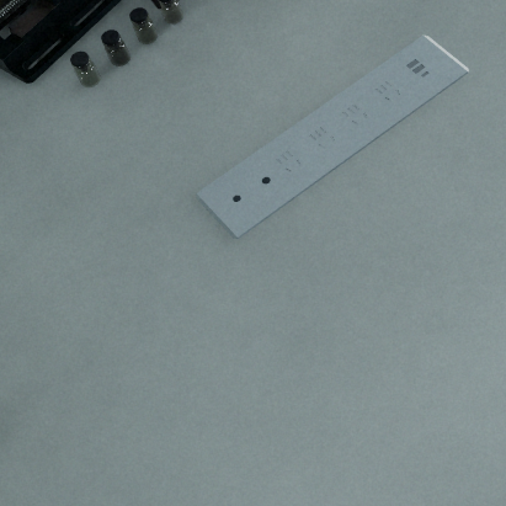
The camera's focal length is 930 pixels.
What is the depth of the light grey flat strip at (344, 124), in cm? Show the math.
Real size ≈ 29.6 cm
Edges: (214, 218), (447, 51)
Size in the image = √((447 − 214)² + (218 − 51)²) = 287 px
Distance from the camera = focal length × real size / size in the image = 930 × 29.6 / 287 = 95.9 cm
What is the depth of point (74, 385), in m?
0.813
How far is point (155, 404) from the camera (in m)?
0.799
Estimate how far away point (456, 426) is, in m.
0.768
